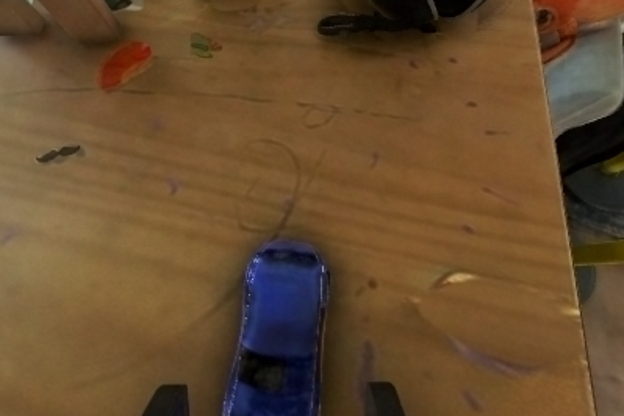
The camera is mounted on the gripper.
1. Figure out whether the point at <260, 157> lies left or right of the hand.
With the gripper as reference, the point at <260, 157> sits to the left.
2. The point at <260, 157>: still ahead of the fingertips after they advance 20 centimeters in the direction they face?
no
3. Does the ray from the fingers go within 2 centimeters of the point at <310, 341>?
yes
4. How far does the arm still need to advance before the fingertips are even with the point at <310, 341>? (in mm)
Counting only the direction the gripper points, the point at <310, 341> is ahead of the jaw tips by 19 millimeters.
